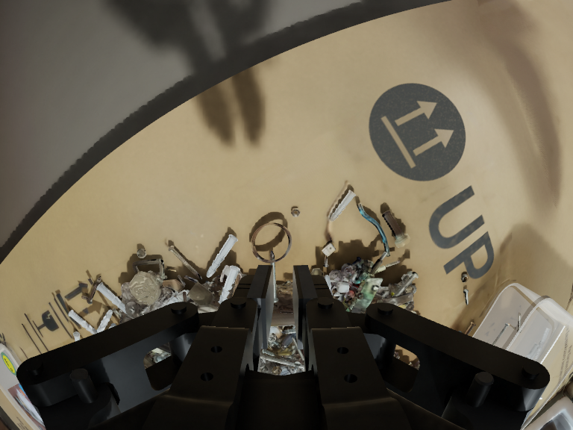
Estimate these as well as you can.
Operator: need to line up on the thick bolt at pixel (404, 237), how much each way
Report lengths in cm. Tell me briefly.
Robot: 8.6 centimetres right and 0.7 centimetres up, then it's aligned.
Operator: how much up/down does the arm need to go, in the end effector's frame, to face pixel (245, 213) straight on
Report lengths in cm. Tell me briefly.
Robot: Estimate: 2.2 centimetres up.
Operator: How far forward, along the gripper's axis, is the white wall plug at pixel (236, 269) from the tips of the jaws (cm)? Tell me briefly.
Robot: 7.0 centimetres ahead.
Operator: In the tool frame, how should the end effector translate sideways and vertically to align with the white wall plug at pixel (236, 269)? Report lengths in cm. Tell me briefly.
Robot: Move 3.5 centimetres left and 1.7 centimetres down.
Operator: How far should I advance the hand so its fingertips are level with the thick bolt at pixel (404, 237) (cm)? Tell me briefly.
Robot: 6.5 centimetres along the approach axis.
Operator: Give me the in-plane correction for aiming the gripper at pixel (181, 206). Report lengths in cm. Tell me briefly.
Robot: 7.7 centimetres left and 2.8 centimetres up.
